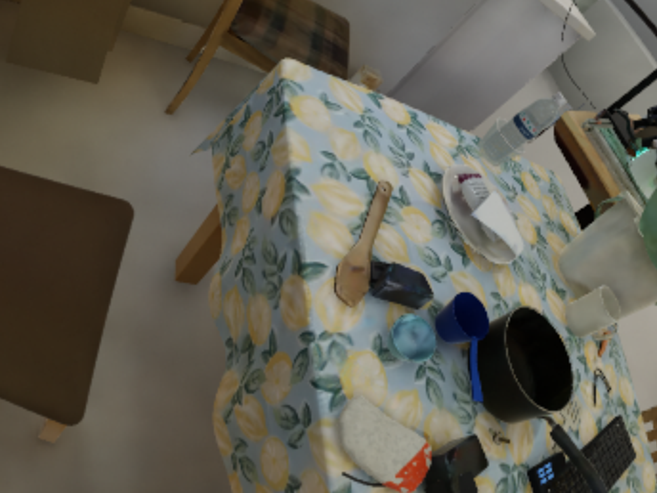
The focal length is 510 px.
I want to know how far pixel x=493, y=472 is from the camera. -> 701 millimeters.
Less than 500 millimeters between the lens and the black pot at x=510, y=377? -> No.
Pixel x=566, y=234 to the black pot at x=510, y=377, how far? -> 652 millimeters.
